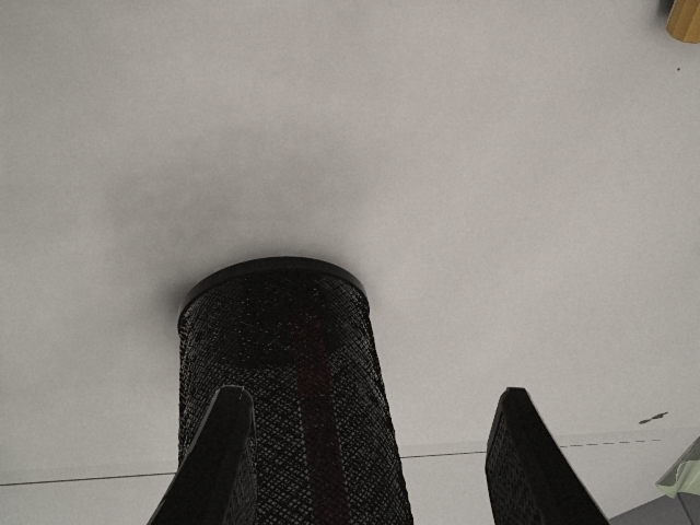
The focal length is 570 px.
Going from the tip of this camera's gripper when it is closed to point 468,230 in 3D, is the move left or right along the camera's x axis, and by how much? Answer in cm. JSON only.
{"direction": "right", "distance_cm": 4.2}

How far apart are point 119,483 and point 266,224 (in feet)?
0.927

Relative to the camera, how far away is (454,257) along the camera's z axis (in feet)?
0.777

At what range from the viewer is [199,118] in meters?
0.160

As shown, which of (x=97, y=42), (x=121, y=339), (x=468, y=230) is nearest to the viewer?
(x=97, y=42)

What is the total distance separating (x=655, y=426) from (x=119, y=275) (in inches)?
18.73

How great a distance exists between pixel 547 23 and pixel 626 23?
24 mm

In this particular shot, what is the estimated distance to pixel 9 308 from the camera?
21.5cm

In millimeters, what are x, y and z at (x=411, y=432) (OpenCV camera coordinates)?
(44, 122, 404)

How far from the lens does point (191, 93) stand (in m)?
0.153

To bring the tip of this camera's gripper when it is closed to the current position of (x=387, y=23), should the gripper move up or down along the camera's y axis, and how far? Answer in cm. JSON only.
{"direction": "up", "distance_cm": 9.4}

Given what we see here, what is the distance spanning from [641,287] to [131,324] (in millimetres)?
243

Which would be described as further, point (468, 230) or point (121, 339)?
point (121, 339)

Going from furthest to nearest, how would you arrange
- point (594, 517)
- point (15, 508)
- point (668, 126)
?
1. point (15, 508)
2. point (668, 126)
3. point (594, 517)

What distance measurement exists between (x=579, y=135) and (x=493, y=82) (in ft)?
0.142

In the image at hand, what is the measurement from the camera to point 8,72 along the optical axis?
0.140 meters

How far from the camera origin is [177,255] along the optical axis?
0.677 feet

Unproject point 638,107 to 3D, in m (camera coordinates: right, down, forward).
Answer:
(0.094, -0.051, 0.185)

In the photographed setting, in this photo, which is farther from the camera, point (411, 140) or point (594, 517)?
point (411, 140)

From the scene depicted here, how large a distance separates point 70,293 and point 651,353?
334 millimetres

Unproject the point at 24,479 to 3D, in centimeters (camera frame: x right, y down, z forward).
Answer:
(-20.4, 13.6, 35.5)

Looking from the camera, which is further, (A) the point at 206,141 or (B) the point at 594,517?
(A) the point at 206,141

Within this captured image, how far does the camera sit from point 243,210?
0.193 meters

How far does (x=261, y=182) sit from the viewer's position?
0.184 m

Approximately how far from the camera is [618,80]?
0.572 feet

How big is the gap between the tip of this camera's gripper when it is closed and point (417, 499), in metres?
0.503

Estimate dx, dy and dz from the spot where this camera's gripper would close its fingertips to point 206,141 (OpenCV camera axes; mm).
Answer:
(-47, -68, 54)
